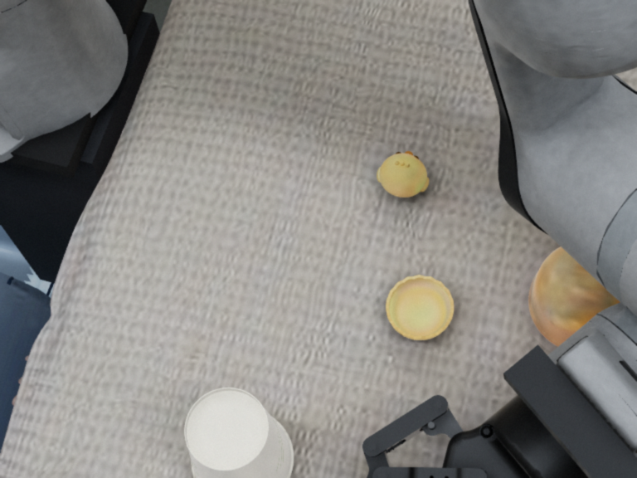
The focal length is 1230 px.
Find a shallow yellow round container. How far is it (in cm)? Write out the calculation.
Location: (426, 314)
Endpoints: (385, 307), (453, 307)
Apparent size = 453 - 385 = 68 px
Actual size ≈ 4.7 cm
Depth = focal length · actual size / apparent size = 1230 · 4.7 / 68 = 85.0 cm
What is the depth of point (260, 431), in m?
0.76
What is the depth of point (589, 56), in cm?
48.9
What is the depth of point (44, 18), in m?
0.84
